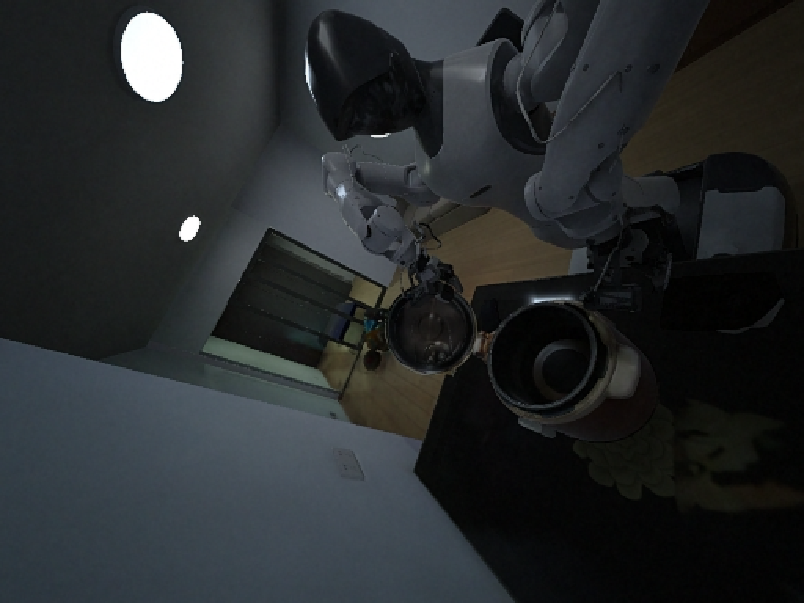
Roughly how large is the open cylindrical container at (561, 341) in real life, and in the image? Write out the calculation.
Actual size ≈ 23.4 cm
Edges: (502, 395), (582, 315)
Apparent size = √((582 - 502)² + (395 - 315)²) = 113 px
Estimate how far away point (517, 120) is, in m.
0.487
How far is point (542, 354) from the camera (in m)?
0.649
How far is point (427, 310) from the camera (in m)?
0.760
